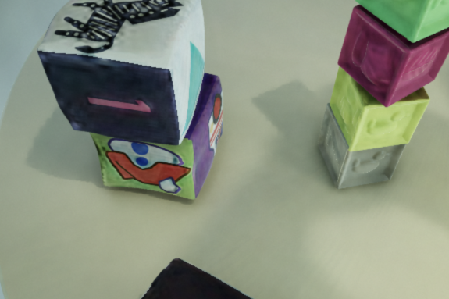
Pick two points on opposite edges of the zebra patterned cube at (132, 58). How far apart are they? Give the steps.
Actual size ≈ 10.5 cm
Opposite edges: (38, 47), (204, 68)
Apparent size = √((204 − 38)² + (68 − 47)²) = 167 px
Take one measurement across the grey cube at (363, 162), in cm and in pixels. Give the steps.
Actual size ≈ 7.7 cm
Opposite edges: (318, 138), (391, 177)
Apparent size = √((391 − 318)² + (177 − 138)²) = 83 px
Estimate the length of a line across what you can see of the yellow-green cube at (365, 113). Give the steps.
Actual size ≈ 7.6 cm
Opposite edges: (330, 105), (416, 126)
Apparent size = √((416 − 330)² + (126 − 105)²) = 89 px
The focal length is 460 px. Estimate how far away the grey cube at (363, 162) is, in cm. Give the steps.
Distance = focal length × actual size / apparent size = 460 × 7.7 / 83 = 42.7 cm
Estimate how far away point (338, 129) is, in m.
0.391
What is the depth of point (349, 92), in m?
0.359
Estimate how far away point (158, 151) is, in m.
0.330
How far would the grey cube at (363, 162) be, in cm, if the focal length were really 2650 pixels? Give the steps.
Distance = focal length × actual size / apparent size = 2650 × 7.7 / 83 = 245.8 cm
